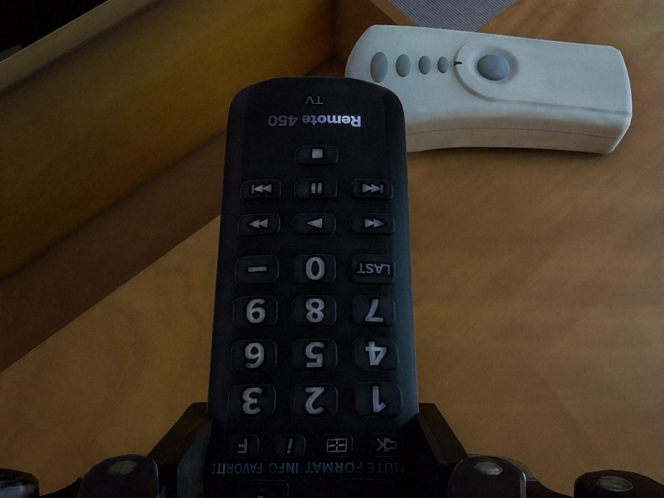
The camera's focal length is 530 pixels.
depth reading for the white remote control located at (528, 98): 235 mm
the black remote control located at (334, 192) vs the point at (98, 480) depth delta: 54 mm
the point at (490, 120) z-depth: 240 mm
the point at (176, 142) camera distance: 489 mm
Euclidean the black remote control located at (334, 192)–the white remote control located at (528, 98): 139 mm
closest to lens, the point at (79, 148) or the point at (294, 63): the point at (79, 148)
